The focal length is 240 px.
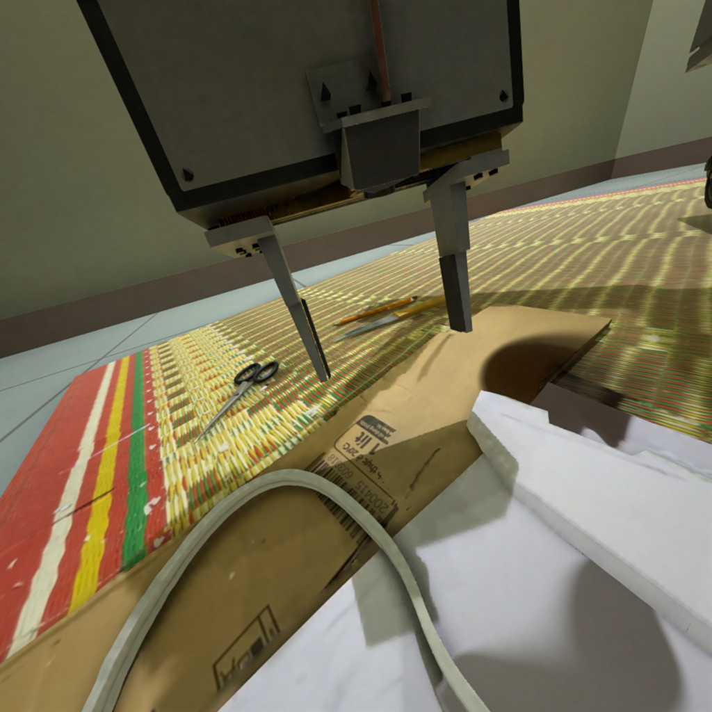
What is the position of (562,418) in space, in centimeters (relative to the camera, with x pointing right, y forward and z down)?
(12.9, 15.3, 3.9)

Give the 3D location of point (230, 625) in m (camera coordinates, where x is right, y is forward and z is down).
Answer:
(-0.054, 0.105, 0.116)

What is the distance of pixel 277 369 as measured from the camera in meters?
0.313

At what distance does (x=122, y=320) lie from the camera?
88.6cm

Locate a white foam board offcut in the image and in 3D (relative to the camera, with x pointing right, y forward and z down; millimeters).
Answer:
(668,541), at (121, 95, 72)

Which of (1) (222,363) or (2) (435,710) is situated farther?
(1) (222,363)

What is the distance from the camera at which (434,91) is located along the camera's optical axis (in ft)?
0.322

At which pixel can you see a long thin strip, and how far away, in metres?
[470, 699], 0.068 metres

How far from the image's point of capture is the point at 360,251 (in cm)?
113.1

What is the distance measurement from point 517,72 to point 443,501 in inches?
7.70

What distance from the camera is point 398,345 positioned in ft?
1.001

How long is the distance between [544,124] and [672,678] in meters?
1.973

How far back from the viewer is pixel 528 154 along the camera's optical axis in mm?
1299

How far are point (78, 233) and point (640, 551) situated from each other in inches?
50.28

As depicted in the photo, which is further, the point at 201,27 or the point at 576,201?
the point at 576,201

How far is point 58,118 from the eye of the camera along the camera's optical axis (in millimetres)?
672

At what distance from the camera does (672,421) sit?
0.150 m

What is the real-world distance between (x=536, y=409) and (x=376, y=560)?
13.0 cm
